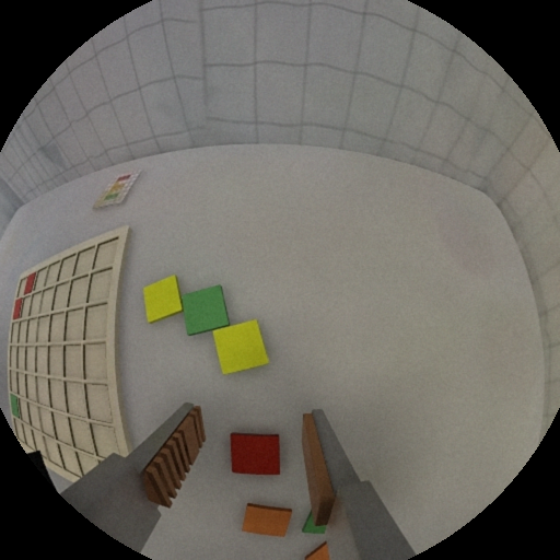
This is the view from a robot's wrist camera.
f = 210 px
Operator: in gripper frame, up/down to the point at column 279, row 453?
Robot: down 34 millimetres
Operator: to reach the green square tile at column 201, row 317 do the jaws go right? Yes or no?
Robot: no
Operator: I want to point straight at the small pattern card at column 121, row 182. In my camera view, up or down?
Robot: up
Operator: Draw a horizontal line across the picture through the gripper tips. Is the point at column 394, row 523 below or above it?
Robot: below
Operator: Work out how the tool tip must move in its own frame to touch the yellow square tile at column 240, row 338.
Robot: left 11 millimetres / up 25 millimetres / forward 43 millimetres
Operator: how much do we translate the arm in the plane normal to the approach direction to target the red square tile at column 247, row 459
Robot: left 6 millimetres / down 38 millimetres
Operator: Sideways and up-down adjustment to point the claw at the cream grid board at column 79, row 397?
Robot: left 133 millimetres / down 30 millimetres
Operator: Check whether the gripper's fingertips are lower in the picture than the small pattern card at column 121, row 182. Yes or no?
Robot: yes
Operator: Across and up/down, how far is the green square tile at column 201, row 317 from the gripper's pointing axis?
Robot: left 34 millimetres / up 35 millimetres
